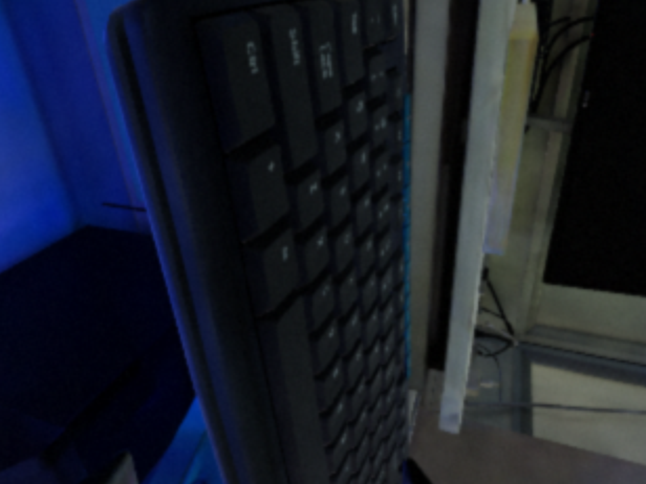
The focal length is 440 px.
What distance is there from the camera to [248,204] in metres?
0.11

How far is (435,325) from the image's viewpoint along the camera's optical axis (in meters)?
0.38

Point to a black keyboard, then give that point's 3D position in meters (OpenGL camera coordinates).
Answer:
(321,187), at (0.000, 0.018, -0.144)

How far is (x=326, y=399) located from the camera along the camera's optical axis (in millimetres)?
168

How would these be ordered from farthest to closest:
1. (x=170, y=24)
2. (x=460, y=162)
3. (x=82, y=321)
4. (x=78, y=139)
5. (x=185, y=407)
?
1. (x=78, y=139)
2. (x=185, y=407)
3. (x=82, y=321)
4. (x=460, y=162)
5. (x=170, y=24)

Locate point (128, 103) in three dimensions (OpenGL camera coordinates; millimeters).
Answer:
(-38, 28, -88)

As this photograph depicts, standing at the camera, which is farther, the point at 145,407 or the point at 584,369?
the point at 584,369

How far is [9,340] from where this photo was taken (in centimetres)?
64.7

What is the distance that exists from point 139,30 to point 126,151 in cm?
99.0

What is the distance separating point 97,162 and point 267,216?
991 millimetres

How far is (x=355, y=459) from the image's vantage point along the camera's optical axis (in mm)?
214

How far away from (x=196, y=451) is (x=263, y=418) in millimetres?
394

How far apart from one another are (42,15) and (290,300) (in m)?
0.94

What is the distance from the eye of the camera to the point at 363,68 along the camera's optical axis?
157 mm

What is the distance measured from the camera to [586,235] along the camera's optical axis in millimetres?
606

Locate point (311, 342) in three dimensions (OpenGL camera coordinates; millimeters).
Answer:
(-3, -34, -153)

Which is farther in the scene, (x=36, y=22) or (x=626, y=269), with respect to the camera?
(x=36, y=22)

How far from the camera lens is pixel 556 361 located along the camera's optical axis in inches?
32.08
